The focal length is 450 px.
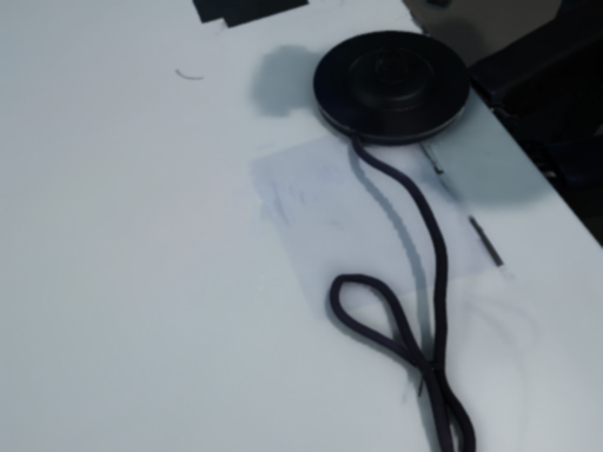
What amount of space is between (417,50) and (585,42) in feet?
1.548

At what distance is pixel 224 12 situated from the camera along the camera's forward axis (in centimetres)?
53.6

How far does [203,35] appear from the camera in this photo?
1.697 ft

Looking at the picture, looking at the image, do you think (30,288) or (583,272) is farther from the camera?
(30,288)

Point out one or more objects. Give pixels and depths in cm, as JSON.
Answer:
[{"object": "black power cord", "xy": [433, 385], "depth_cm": 28.4}]

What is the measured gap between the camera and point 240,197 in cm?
39.6

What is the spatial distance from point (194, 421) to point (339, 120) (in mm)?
273

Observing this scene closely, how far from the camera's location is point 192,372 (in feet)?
1.051

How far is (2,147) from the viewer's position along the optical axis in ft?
1.483

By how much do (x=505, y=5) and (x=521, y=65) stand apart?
116.8cm

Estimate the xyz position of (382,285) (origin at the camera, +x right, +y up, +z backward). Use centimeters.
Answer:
(5.9, -4.4, -33.1)

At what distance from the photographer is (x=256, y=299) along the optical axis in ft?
1.131

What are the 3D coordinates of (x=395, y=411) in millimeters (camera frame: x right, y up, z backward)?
(61, -122, -296)

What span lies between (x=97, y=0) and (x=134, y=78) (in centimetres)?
17.0

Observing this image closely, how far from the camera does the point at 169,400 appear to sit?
31.2 cm

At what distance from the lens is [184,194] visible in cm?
40.2

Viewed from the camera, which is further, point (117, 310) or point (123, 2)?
point (123, 2)

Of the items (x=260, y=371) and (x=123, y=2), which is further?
(x=123, y=2)
